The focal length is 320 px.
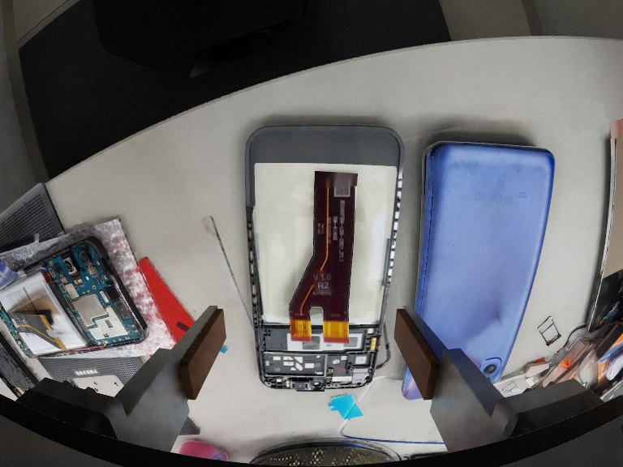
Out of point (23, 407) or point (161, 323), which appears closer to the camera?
point (23, 407)

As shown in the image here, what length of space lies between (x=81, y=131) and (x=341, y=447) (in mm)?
1180

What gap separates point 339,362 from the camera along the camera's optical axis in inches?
7.36

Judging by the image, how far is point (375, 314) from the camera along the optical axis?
174 mm

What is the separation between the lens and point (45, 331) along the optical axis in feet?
0.531

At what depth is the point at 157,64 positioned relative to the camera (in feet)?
1.767

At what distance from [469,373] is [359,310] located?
10.1 centimetres

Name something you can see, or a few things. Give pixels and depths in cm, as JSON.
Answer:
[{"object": "blue phone", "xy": [479, 306], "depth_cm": 15.7}, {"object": "white cable", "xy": [526, 372], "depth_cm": 19.8}, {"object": "red flat sheet", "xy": [156, 289], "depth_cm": 17.2}, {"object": "opened phone", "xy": [92, 316], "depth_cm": 16.8}, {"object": "black square screw mat", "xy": [15, 223], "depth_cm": 15.5}]

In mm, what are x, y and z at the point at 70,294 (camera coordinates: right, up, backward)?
(-156, -40, -163)

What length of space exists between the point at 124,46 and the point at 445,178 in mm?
708

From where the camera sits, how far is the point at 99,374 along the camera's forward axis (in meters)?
0.201

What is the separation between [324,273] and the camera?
15.5cm

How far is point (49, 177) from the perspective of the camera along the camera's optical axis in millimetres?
927

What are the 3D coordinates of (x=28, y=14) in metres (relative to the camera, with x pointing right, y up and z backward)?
(-1.118, 0.865, -0.684)

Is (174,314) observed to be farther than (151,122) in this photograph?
No

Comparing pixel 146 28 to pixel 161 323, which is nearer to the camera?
pixel 161 323

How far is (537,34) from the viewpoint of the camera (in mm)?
734

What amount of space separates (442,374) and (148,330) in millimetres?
171
